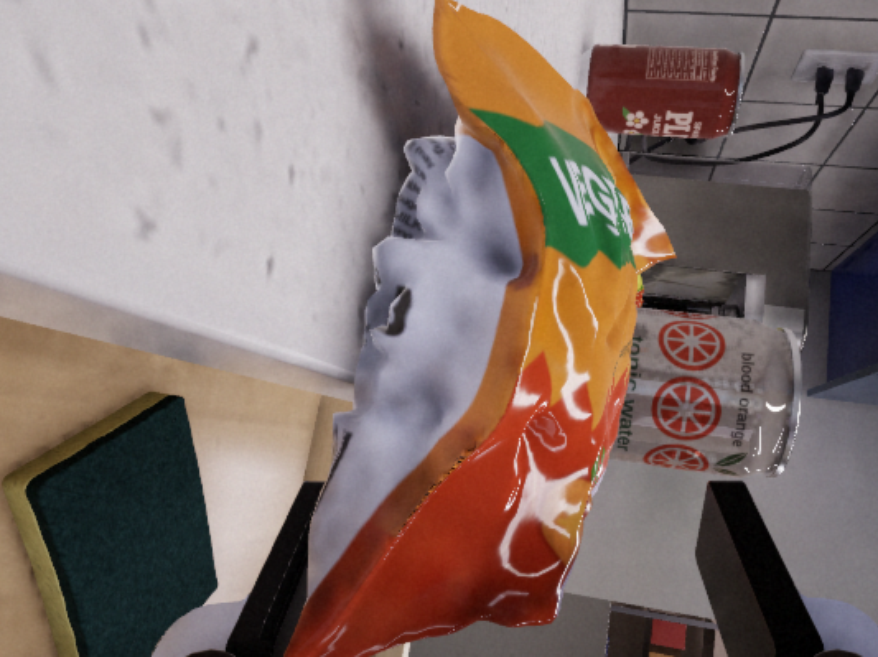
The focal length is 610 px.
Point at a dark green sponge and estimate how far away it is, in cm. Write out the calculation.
Pixel: (104, 481)
Opposite edges: (31, 562), (205, 505)
Size in the image = sqrt((205 - 31)**2 + (562 - 505)**2) = 183 px
True size ~ 7.1 cm
Depth = focal length * true size / size in the image = 610 * 7.1 / 183 = 23.7 cm
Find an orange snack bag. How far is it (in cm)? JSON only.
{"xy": [415, 555], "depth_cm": 9.1}
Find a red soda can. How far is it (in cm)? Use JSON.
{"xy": [691, 74], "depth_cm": 38.7}
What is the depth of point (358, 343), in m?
0.108
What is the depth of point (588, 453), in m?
0.111
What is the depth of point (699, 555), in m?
0.126
